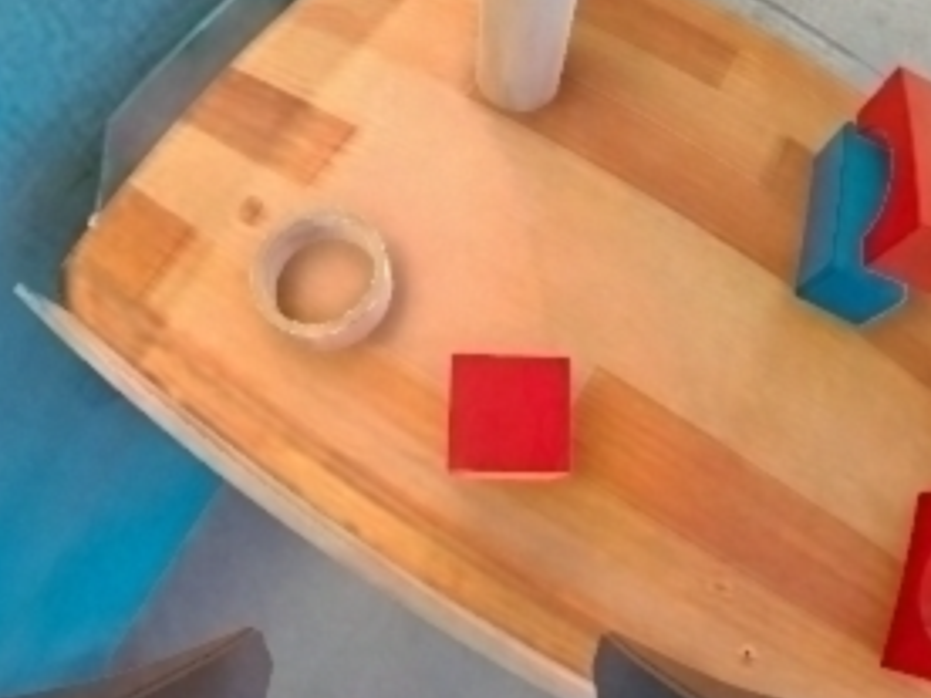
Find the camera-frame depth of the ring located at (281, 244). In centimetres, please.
~17.8 centimetres
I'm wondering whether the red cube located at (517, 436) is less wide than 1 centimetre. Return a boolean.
False
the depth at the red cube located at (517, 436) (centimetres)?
~14.2 centimetres
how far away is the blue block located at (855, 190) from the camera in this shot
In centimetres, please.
~16.3 centimetres
